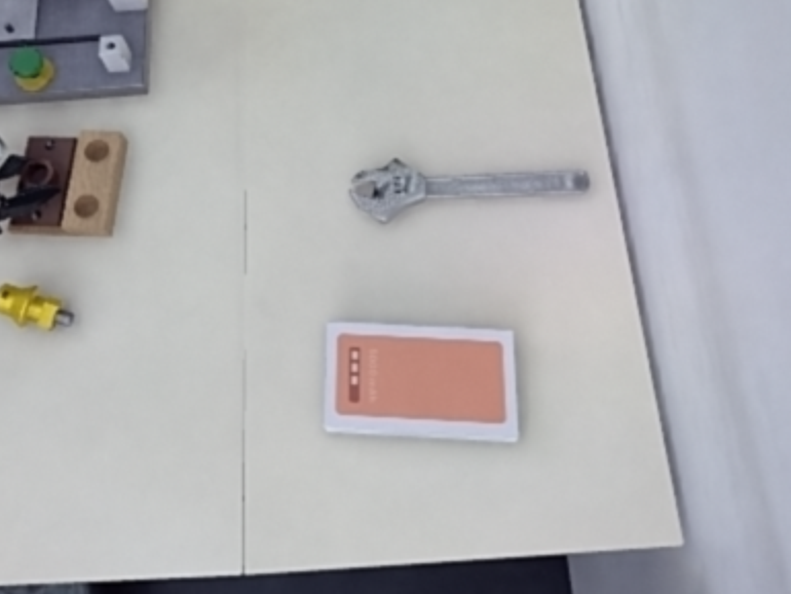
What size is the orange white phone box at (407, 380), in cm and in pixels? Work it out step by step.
Physical size ≈ 18.0 cm
Edge pixels: (324, 376), (515, 386)
Size in pixels = sqrt((515 - 324)^2 + (386 - 376)^2) = 191 px
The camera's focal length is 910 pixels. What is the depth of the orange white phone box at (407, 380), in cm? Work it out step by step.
Distance = focal length * physical size / size in pixels = 910 * 18.0 / 191 = 85.8 cm
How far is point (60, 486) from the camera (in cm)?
86.8
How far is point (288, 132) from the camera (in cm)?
101.1
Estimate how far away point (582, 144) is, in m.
0.99
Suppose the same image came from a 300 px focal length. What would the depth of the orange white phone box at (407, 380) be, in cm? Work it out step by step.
Distance = focal length * physical size / size in pixels = 300 * 18.0 / 191 = 28.3 cm
